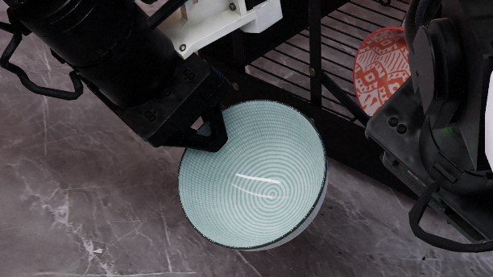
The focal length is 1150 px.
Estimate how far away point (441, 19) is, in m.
0.469
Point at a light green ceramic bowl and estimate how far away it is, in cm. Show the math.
Pixel: (292, 165)
Edges: (200, 235), (310, 120)
Size in the image = √((310 - 200)² + (235 - 120)²) = 159 px
True size ≈ 11.3 cm
Depth = focal length × true size / size in the image = 1150 × 11.3 / 159 = 81.7 cm
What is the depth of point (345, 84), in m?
1.176
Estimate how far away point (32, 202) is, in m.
1.047
